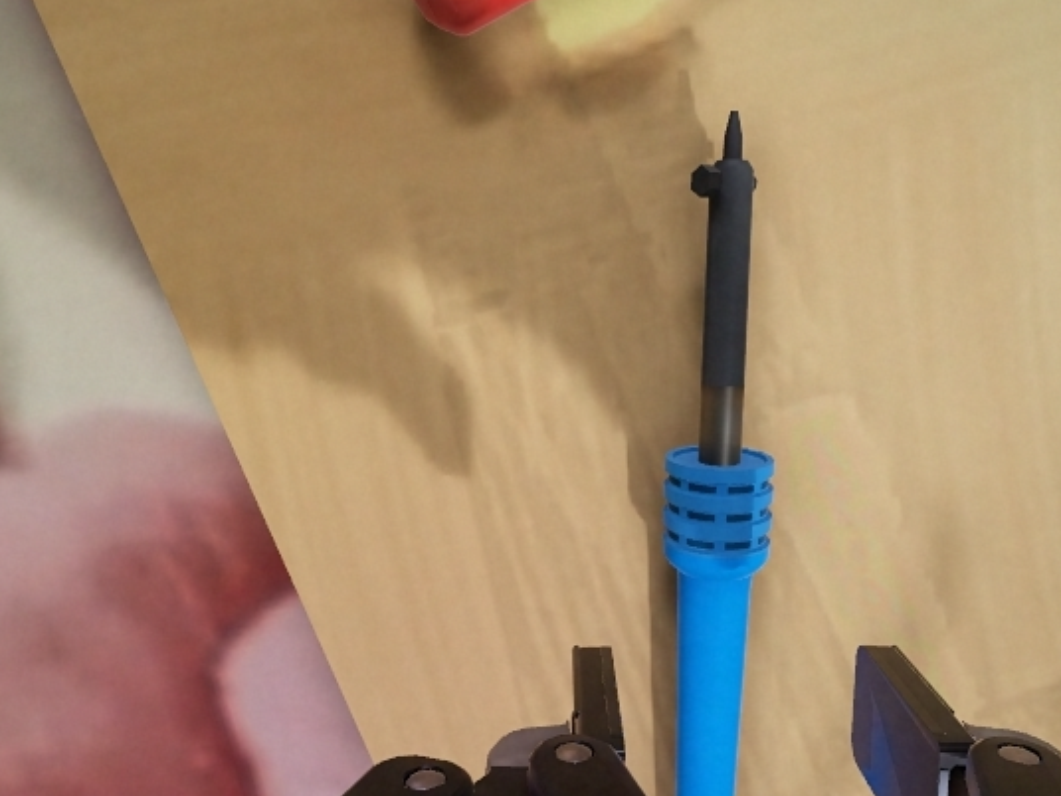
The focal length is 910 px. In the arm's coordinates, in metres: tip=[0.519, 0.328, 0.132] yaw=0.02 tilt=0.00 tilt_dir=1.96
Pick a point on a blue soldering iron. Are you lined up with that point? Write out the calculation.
Blue soldering iron: pixel (697, 515)
Spot straight below the gripper: (700, 618)
Offset right in the image ≈ -0.002 m
Offset up in the image ≈ 0.024 m
Image right, in the arm's axes = (cos(yaw), sin(yaw)) = (cos(0.02), sin(0.02)) = (1.000, 0.020)
Image up, in the arm's axes = (-sin(yaw), cos(yaw)) = (-0.020, 1.000)
Move = offset right × image right + offset up × image up = -0.002 × (1.000, 0.020) + 0.024 × (-0.020, 1.000) = (-0.002, 0.024) m
Target = tip + move = (0.519, 0.328) + (-0.002, 0.024) = (0.517, 0.352) m
Length of the move = √((-0.002)² + 0.024²) = 0.024 m
Lined up (within 0.02 m)? 0.024 ≥ 0.02, so no
